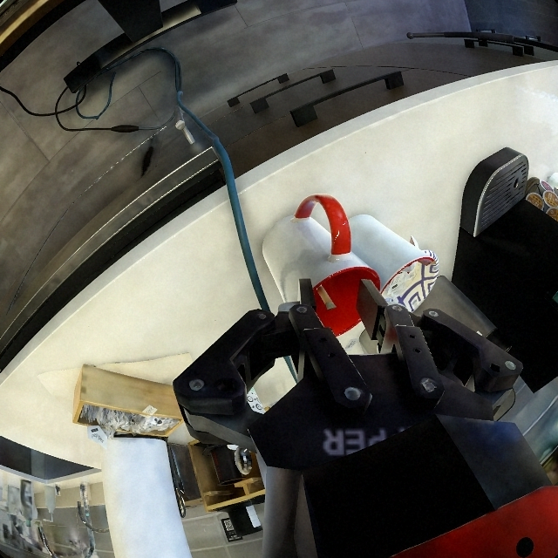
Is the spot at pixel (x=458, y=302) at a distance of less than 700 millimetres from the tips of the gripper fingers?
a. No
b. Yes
b.
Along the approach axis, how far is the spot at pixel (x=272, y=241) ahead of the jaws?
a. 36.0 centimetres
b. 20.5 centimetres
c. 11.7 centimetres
c.
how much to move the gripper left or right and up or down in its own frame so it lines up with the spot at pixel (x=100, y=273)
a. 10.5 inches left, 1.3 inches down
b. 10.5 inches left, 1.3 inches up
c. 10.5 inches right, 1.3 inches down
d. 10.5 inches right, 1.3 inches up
a.
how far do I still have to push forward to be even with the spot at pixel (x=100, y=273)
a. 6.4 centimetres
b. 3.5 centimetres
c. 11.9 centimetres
c.
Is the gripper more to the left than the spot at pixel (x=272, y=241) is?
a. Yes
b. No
b.
